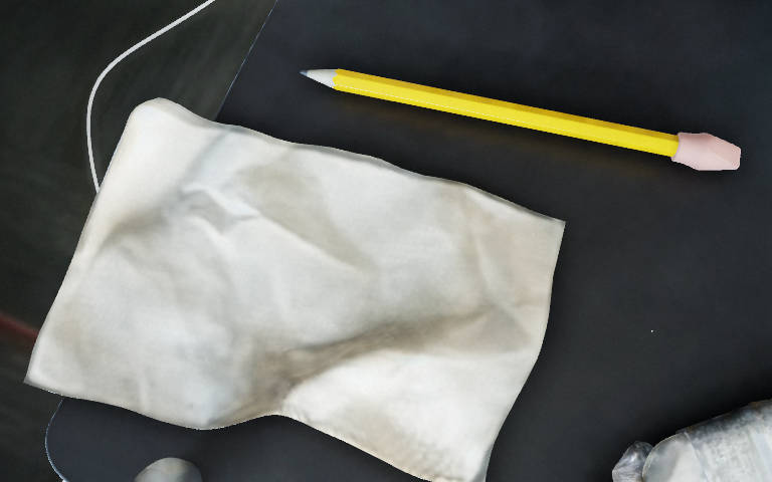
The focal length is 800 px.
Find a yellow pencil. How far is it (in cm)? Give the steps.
Pixel: (694, 149)
Edges: (327, 85), (739, 158)
Size in the image = sqrt((739 - 327)**2 + (158 - 85)**2) = 418 px
Physical size ~ 15.3 cm
Distance from the camera = focal length * physical size / size in the image = 800 * 15.3 / 418 = 29.3 cm
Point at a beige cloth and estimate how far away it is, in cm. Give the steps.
Pixel: (332, 244)
Edges: (80, 237), (534, 364)
Size in the image = sqrt((534 - 80)**2 + (364 - 237)**2) = 471 px
Physical size ~ 16.2 cm
Distance from the camera = focal length * physical size / size in the image = 800 * 16.2 / 471 = 27.5 cm
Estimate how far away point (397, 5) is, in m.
0.318
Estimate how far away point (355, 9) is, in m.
0.317
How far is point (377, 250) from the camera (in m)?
0.282
